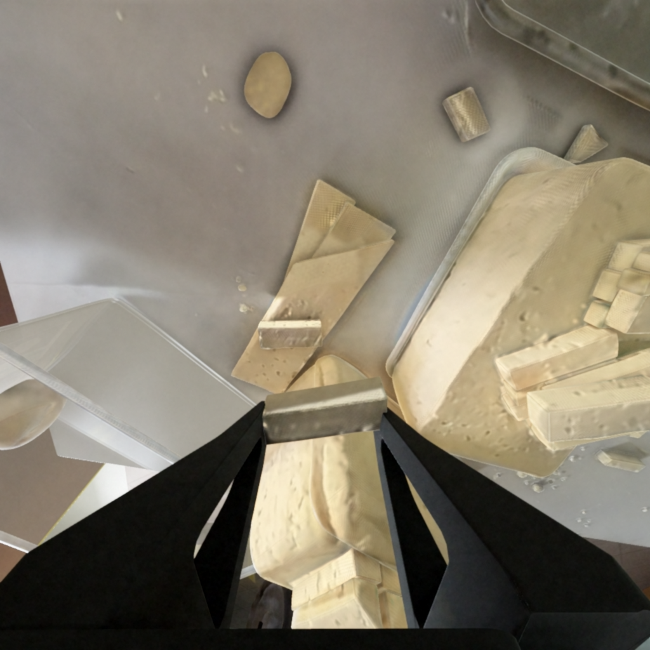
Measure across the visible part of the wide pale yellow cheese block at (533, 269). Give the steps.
True size ≈ 17.2 cm
Edge pixels: (466, 458), (570, 166)
Size in pixels = √((570 − 466)² + (458 − 166)²) = 310 px
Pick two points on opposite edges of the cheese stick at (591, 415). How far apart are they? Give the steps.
True size ≈ 2.4 cm
Edge pixels: (587, 383), (595, 438)
Size in pixels = √((595 − 587)² + (438 − 383)²) = 56 px
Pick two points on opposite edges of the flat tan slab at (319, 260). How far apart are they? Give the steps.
True size ≈ 5.9 cm
Edge pixels: (294, 251), (366, 279)
Size in pixels = √((366 − 294)² + (279 − 251)²) = 77 px
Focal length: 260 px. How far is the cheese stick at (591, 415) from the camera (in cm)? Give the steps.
Distance from the camera = focal length × true size / size in pixels = 260 × 2.4 / 56 = 11.1 cm
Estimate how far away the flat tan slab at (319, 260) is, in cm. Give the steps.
Distance from the camera = focal length × true size / size in pixels = 260 × 5.9 / 77 = 19.9 cm
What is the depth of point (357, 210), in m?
0.174
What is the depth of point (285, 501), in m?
0.140
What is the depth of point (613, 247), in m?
0.115
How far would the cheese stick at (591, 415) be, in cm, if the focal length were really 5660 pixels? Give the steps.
Distance from the camera = focal length × true size / size in pixels = 5660 × 2.4 / 56 = 242.6 cm
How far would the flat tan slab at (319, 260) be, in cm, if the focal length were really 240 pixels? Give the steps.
Distance from the camera = focal length × true size / size in pixels = 240 × 5.9 / 77 = 18.4 cm
